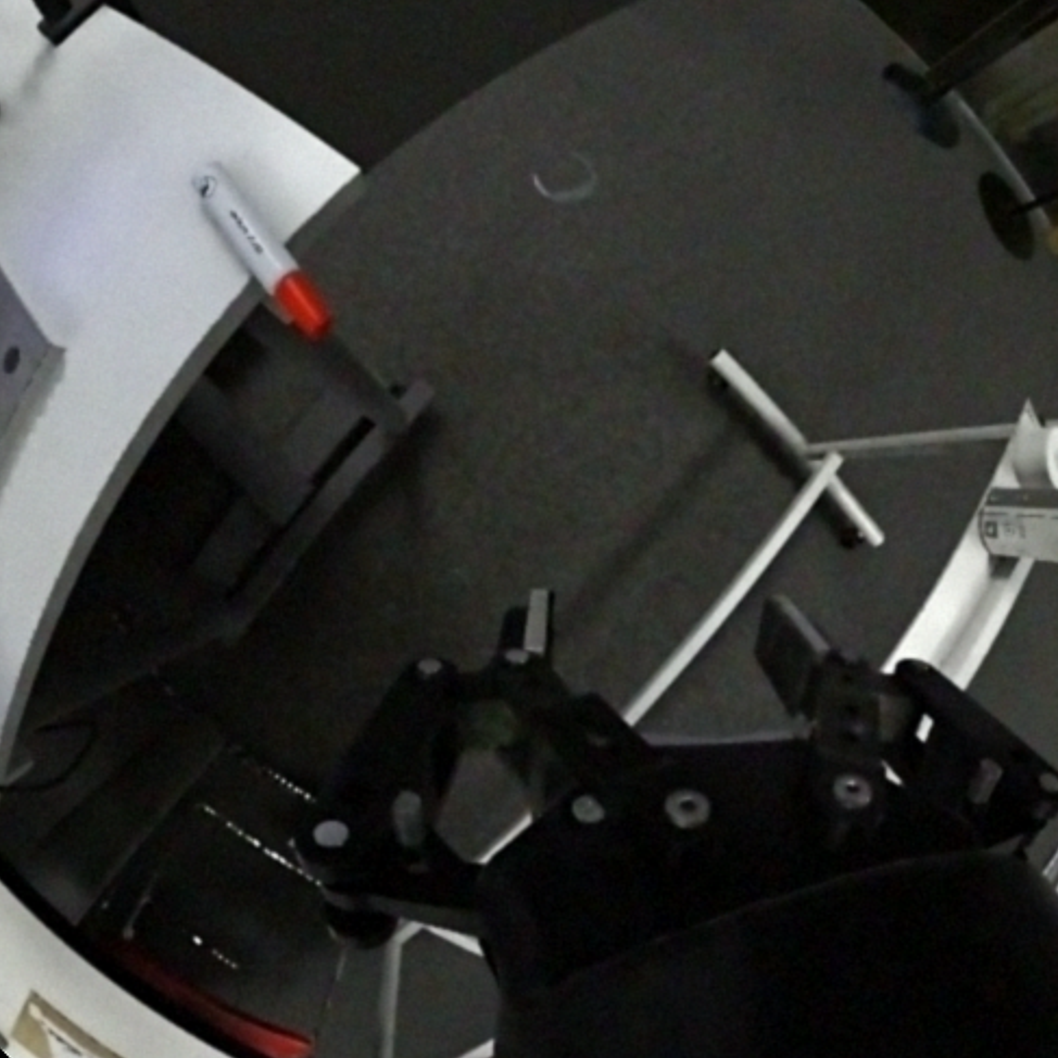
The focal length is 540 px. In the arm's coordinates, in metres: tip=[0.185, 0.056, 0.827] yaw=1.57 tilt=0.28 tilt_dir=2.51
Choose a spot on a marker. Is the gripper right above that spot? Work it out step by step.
Marker: at (229, 196)
Spot straight below the gripper: (504, 507)
Offset right in the picture ≈ -0.189 m
Offset up in the picture ≈ 0.173 m
Picture right, in the arm's axes = (cos(yaw), sin(yaw)) = (cos(1.57), sin(1.57)) = (0.001, 1.000)
Picture up, in the arm's axes = (-sin(yaw), cos(yaw)) = (-1.000, 0.001)
Move = offset right * picture right + offset up * picture up = -0.189 * (0.001, 1.000) + 0.173 * (-1.000, 0.001) = (-0.173, -0.189) m
Goal = tip + move = (0.185, 0.056) + (-0.173, -0.189) = (0.012, -0.133) m
Distance to move = sqrt((-0.173)^2 + (-0.189)^2) = 0.256 m
Lined up (within 0.02 m)? 0.256 >= 0.02, so no
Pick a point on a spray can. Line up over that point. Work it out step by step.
Spray can: at (1048, 518)
Spot straight below the gripper: (504, 507)
Offset right in the picture ≈ 0.396 m
Offset up in the picture ≈ 0.036 m (measured parallel to the ground, though from here the point appears below the landing spot)
Picture right, in the arm's axes = (cos(yaw), sin(yaw)) = (cos(1.57), sin(1.57)) = (0.001, 1.000)
Picture up, in the arm's axes = (-sin(yaw), cos(yaw)) = (-1.000, 0.001)
Move = offset right * picture right + offset up * picture up = 0.396 * (0.001, 1.000) + 0.036 * (-1.000, 0.001) = (-0.036, 0.396) m
Goal = tip + move = (0.185, 0.056) + (-0.036, 0.396) = (0.149, 0.452) m
Distance to move = sqrt((-0.036)^2 + 0.396^2) = 0.398 m
Lined up already (within 0.02 m)? 0.398 >= 0.02, so no
